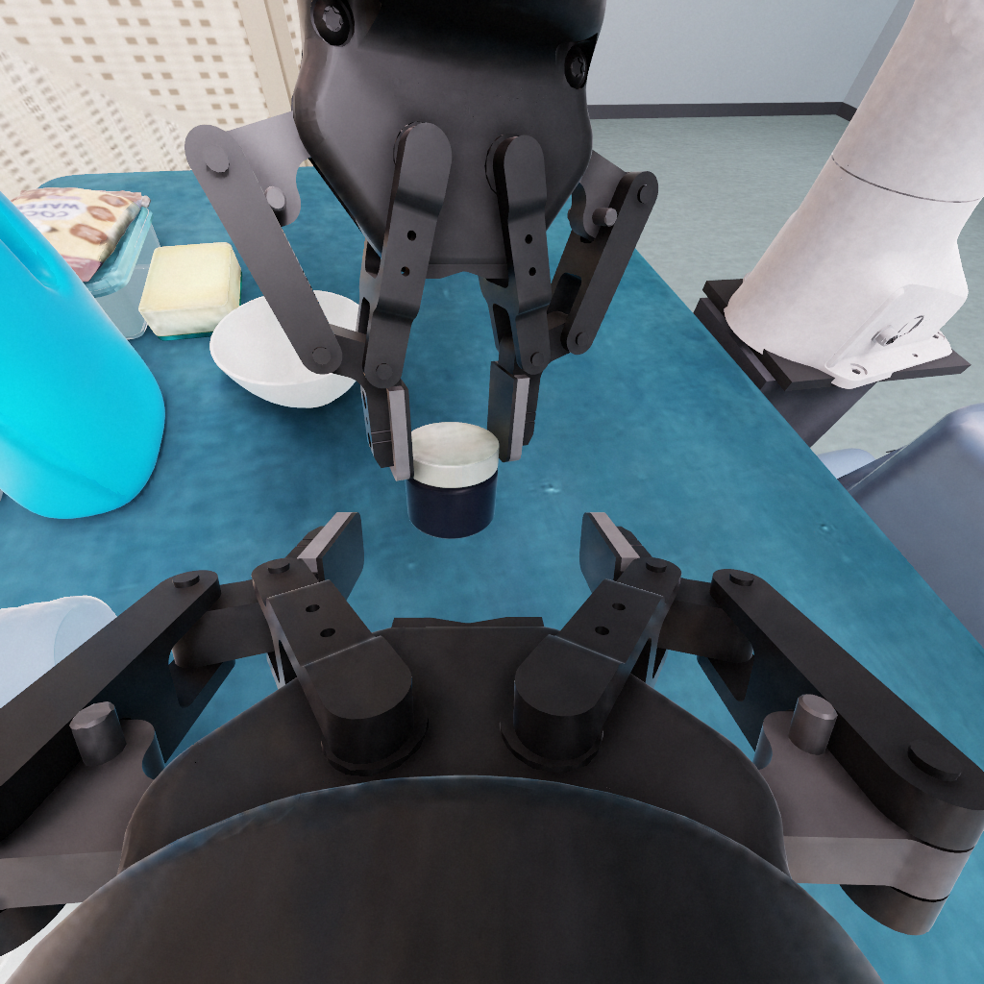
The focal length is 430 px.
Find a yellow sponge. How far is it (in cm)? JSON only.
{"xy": [171, 308], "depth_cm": 37.0}
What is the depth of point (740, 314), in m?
0.436
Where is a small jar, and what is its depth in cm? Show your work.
Location: (437, 522)
Opposite edges: (407, 511), (495, 501)
Size in the image = sqrt((495 - 407)^2 + (511 - 501)^2) = 89 px
True size: about 3.9 cm
Depth = focal length * true size / size in the image = 430 * 3.9 / 89 = 18.8 cm
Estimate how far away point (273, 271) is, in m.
0.113
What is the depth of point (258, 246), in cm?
10.9
